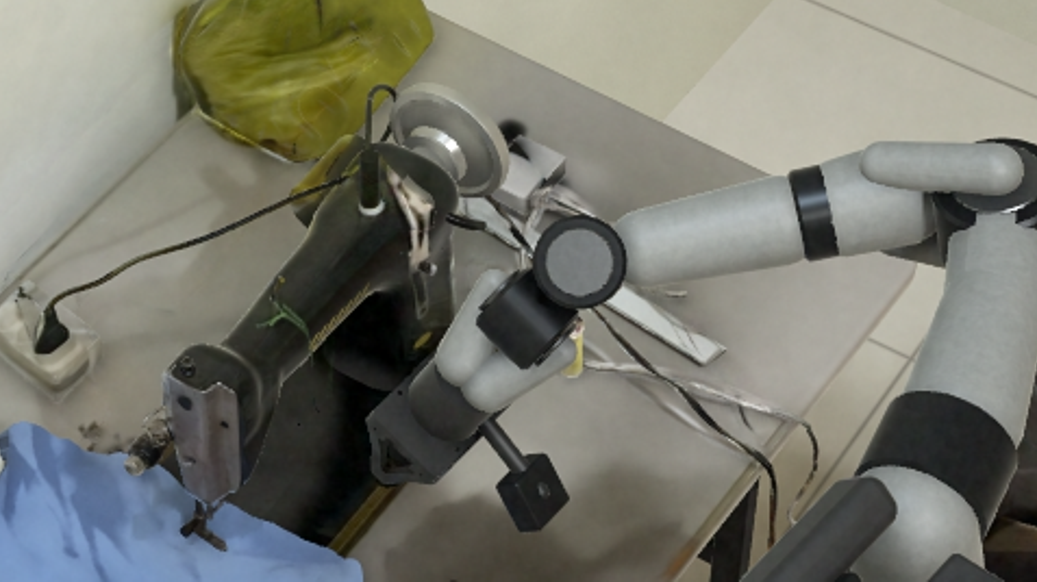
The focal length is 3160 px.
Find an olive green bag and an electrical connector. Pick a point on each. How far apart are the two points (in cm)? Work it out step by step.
Olive green bag: pixel (307, 5), depth ≈ 272.9 cm
Electrical connector: pixel (44, 339), depth ≈ 251.6 cm
Difference in the image plane ≈ 33.7 cm
Depth difference = 272.9 - 251.6 = 21.3 cm
Straight-line distance = √(difference in the image plane² + depth difference²) = √(33.7² + 21.3²) = 39.9 cm
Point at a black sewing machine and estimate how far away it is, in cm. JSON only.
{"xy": [279, 365], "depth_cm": 233.6}
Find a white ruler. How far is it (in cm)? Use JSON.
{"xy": [707, 355], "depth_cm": 256.0}
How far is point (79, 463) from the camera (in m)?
2.443
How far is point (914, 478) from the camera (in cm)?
191.3
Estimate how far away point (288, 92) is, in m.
2.726
